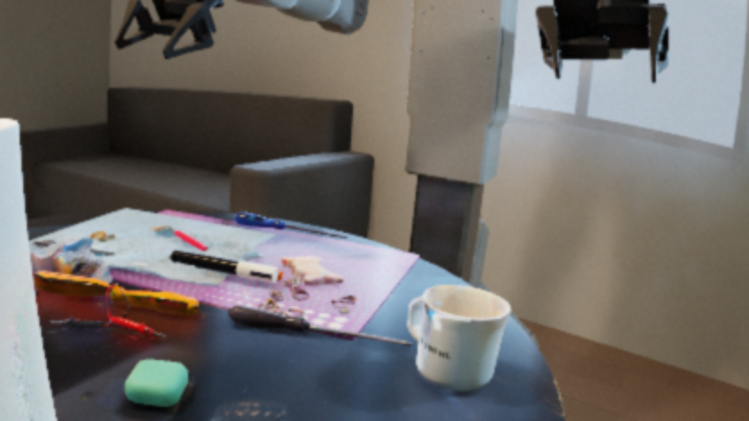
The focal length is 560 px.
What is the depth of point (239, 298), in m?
0.625
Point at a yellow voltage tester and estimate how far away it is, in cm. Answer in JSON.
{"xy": [83, 285], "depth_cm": 59.4}
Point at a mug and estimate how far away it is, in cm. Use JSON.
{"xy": [466, 326], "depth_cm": 43.5}
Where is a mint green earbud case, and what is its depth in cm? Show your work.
Pixel: (160, 375)
Edges: (127, 379), (186, 386)
Size in pixels = sqrt((186 - 127)**2 + (386 - 379)**2) = 59 px
Real size ~ 4.7 cm
Distance from the camera = focal length * real size / size in pixels = 560 * 4.7 / 59 = 44.6 cm
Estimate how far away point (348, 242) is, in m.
0.842
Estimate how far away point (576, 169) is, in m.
2.126
